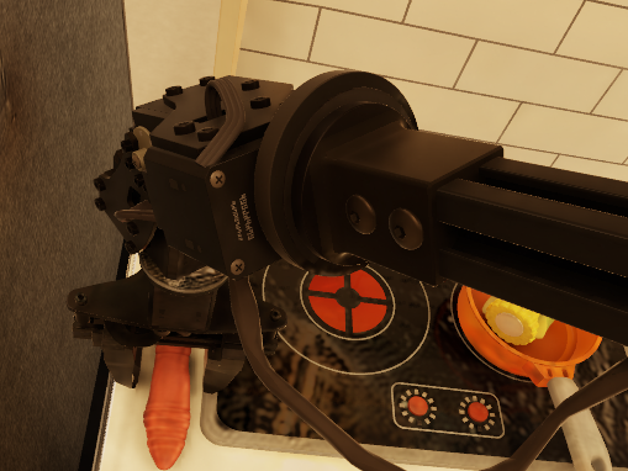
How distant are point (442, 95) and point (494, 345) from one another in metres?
0.173

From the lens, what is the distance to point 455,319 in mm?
423

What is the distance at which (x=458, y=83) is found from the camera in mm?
451

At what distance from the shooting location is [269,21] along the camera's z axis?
0.414 metres

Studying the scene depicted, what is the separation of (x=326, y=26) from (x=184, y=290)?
0.744 feet

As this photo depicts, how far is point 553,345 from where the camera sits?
0.425 metres

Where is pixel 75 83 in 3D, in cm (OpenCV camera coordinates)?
(-28.9, -18.1, 80.9)

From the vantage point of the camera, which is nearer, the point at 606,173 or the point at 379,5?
the point at 379,5

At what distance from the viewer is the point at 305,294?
1.340 feet

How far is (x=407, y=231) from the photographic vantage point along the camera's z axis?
0.135 meters

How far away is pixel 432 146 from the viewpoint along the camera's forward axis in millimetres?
146

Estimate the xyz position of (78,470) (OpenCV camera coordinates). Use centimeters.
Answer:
(-35.7, 35.6, 94.8)

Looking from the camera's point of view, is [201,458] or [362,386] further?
[362,386]

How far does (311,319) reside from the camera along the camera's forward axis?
0.397 m

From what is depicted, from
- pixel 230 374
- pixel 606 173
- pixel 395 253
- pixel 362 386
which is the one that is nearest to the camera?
pixel 395 253

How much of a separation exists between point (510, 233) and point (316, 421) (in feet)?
0.271

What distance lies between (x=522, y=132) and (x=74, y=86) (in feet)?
1.807
